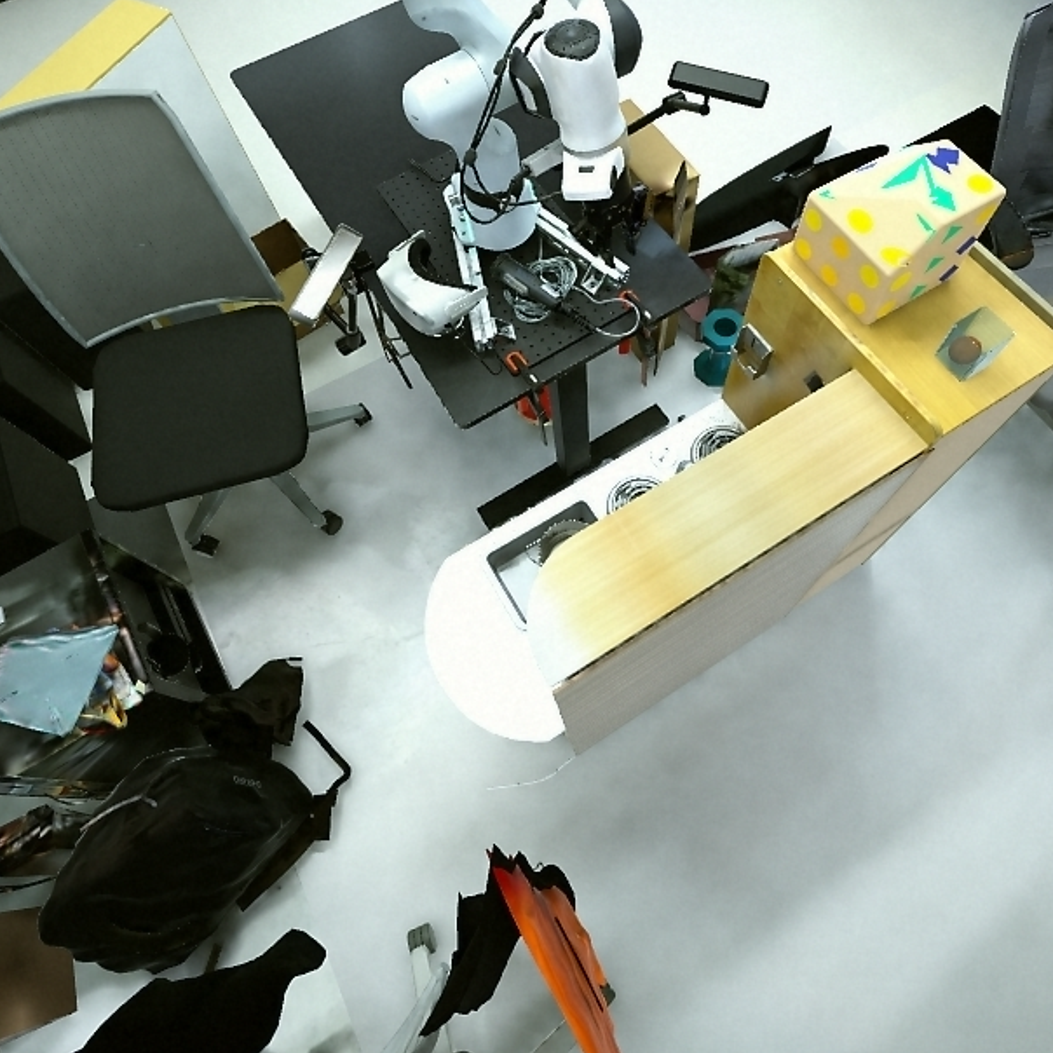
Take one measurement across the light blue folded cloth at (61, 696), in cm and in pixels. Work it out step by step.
Actual span ≈ 20.1 cm
Edge pixels: (61, 629), (61, 737)
Span in the image = 737 − 629 = 108 px
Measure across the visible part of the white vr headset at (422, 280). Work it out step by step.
Actual span ≈ 18.8 cm
Edge pixels: (392, 250), (460, 318)
Span in the image = √((460 − 392)² + (318 − 250)²) = 96 px
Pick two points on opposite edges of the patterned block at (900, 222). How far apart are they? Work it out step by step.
Actual span ≈ 20.9 cm
Edge pixels: (867, 163), (936, 285)
Span in the image = √((936 − 867)² + (285 − 163)²) = 140 px
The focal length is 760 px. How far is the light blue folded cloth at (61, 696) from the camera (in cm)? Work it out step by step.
Depth = focal length × actual span / span in the image = 760 × 20.1 / 108 = 141.4 cm
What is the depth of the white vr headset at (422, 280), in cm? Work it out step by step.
Depth = focal length × actual span / span in the image = 760 × 18.8 / 96 = 148.8 cm
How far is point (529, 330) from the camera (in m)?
1.502
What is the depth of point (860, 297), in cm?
109.6
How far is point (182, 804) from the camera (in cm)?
141.6
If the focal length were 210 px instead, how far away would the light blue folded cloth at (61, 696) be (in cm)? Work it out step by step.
Depth = focal length × actual span / span in the image = 210 × 20.1 / 108 = 39.1 cm
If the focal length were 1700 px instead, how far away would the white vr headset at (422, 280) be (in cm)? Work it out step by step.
Depth = focal length × actual span / span in the image = 1700 × 18.8 / 96 = 332.9 cm
